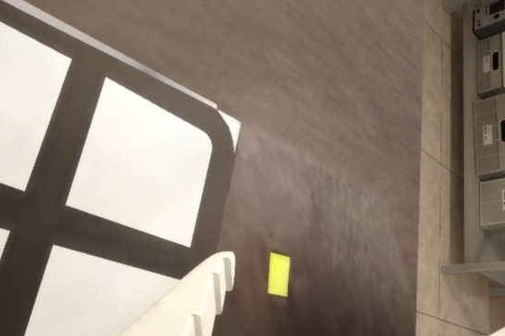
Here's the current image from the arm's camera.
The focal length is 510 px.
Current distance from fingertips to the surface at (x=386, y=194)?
Around 163 mm to the surface at (x=386, y=194).
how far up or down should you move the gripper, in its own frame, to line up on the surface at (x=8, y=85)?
Go 49 mm up.
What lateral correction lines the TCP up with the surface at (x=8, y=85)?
About 86 mm left, I think.
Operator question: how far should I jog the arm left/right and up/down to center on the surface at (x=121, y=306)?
You'd go 55 mm left and 24 mm down.
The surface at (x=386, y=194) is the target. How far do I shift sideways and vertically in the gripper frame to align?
Shift 60 mm right and 45 mm down.
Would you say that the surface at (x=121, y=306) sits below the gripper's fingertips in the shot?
Yes.
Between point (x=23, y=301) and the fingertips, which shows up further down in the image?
In the image, point (x=23, y=301) appears further down.
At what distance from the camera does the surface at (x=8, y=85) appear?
It's about 161 mm away.
